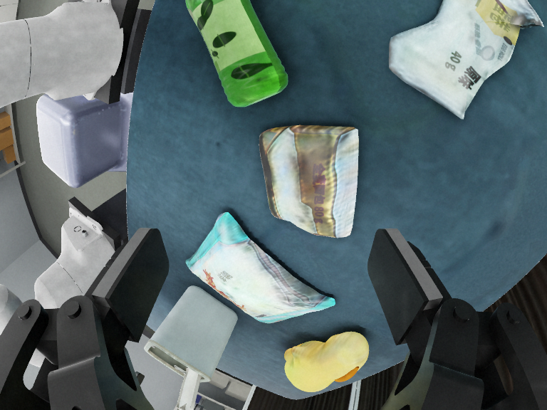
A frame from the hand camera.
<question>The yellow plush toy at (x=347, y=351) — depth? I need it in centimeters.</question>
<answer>35 cm</answer>
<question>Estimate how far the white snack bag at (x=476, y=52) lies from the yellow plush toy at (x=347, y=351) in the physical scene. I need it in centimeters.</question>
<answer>46 cm</answer>
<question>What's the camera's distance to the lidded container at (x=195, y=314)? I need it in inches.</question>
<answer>17 in</answer>
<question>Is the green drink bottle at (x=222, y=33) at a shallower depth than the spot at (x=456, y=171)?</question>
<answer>yes</answer>
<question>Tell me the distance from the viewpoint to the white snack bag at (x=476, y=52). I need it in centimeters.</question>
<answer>15 cm</answer>
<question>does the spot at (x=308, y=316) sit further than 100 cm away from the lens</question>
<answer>no</answer>
